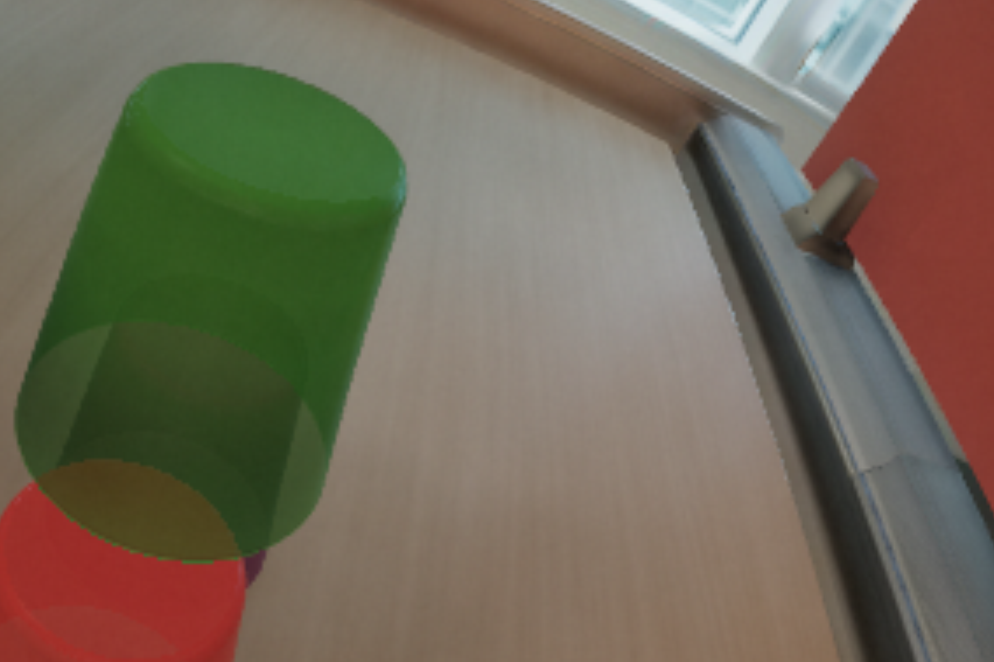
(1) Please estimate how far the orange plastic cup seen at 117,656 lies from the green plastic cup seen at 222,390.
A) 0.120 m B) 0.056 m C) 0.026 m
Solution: B) 0.056 m
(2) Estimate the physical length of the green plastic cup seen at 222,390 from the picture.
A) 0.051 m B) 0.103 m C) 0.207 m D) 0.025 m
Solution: B) 0.103 m
